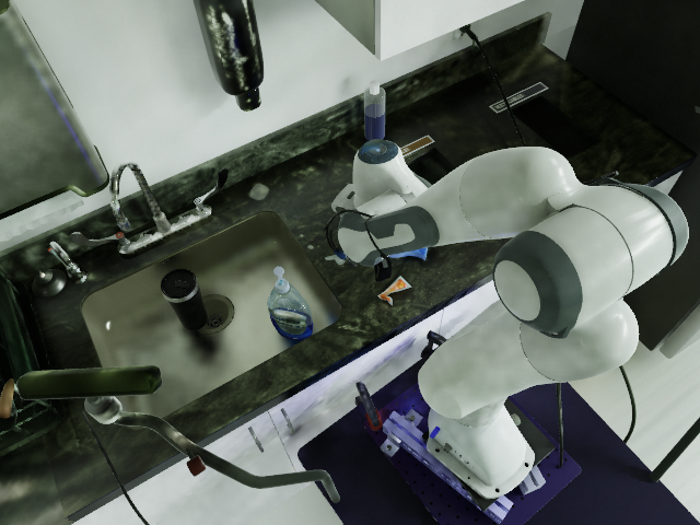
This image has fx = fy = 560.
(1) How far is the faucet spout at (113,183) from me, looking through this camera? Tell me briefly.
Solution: 113.7 centimeters, roughly.
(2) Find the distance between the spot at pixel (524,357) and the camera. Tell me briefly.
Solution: About 70.4 centimeters from the camera.
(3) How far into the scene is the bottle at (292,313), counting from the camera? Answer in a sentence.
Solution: It's 128.6 centimeters away.
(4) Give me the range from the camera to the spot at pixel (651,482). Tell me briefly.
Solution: Somewhere near 115.7 centimeters.
